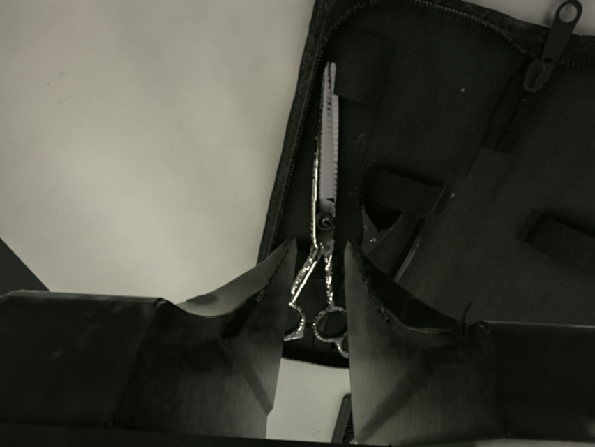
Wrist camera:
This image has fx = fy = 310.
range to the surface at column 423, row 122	5.9 inches
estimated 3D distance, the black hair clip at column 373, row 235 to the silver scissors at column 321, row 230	1.1 inches
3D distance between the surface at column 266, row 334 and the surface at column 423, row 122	4.8 inches
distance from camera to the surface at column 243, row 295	3.1 inches
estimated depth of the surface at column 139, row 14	5.7 inches
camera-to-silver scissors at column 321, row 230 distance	6.4 inches
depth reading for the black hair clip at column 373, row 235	6.5 inches
